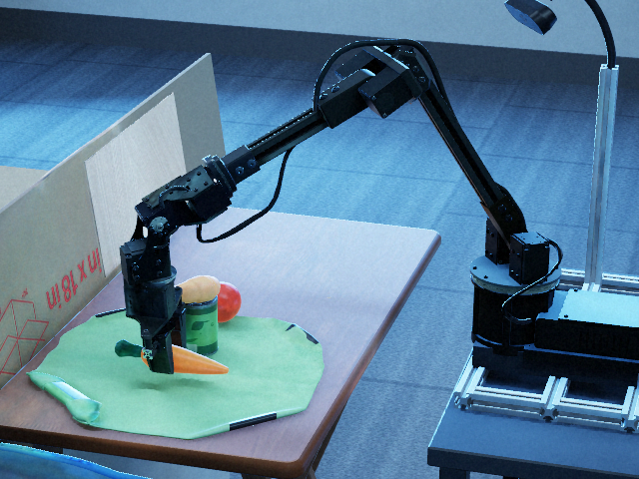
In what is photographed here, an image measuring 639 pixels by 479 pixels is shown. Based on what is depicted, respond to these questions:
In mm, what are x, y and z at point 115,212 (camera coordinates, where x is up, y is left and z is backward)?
(33, 246, -2039)

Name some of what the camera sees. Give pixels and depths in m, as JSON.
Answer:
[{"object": "curved toy food", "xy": [209, 291], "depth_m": 1.788}, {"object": "orange carrot", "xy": [196, 360], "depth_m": 1.730}]

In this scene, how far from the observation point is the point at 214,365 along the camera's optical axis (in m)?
1.729

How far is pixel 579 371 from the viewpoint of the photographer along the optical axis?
1803 mm

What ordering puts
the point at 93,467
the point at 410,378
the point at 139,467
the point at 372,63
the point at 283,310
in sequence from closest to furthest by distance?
1. the point at 93,467
2. the point at 372,63
3. the point at 283,310
4. the point at 139,467
5. the point at 410,378

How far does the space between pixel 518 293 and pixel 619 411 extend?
15.9 cm

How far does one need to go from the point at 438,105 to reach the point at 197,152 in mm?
658

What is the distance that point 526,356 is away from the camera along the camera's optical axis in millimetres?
1808

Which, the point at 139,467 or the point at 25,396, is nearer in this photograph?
the point at 25,396

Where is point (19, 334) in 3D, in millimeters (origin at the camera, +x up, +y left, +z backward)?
(-101, 318, -1793)

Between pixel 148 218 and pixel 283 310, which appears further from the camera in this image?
pixel 283 310

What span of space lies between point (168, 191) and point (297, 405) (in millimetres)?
257

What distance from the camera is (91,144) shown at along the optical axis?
6.505 feet

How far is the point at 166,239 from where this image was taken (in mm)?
1654

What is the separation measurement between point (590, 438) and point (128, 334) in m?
0.517

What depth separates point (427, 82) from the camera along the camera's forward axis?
170.0 cm

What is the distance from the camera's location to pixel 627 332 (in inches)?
69.70

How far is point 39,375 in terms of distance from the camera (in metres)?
1.750
